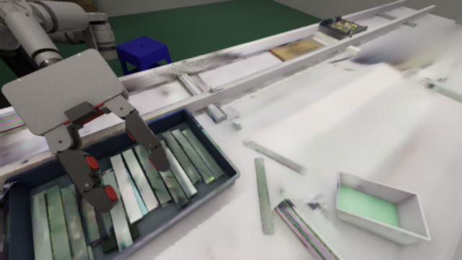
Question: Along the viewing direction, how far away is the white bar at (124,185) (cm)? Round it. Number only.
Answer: 44

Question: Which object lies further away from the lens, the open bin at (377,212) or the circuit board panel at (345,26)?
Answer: circuit board panel

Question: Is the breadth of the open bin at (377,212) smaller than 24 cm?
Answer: Yep

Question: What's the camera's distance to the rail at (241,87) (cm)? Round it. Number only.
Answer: 67

